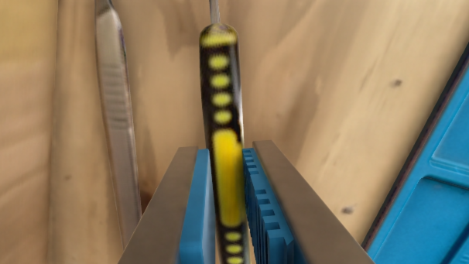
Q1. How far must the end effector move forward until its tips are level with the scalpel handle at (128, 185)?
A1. 0.029 m

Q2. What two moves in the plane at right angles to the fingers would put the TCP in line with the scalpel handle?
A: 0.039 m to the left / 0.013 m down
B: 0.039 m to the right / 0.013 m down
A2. A

